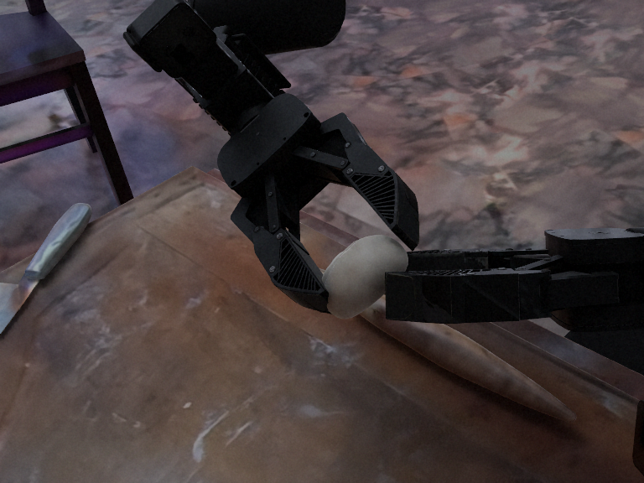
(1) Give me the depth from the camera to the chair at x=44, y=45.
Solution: 190.9 cm
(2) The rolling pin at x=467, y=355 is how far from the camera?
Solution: 72.5 cm
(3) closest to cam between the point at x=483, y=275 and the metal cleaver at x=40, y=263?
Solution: the point at x=483, y=275
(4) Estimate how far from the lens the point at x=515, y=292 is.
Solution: 47.2 cm
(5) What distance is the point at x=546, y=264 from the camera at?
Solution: 50.1 cm
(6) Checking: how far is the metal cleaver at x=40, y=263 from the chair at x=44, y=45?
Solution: 112.0 cm
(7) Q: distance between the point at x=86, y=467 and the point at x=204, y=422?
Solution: 9.9 cm
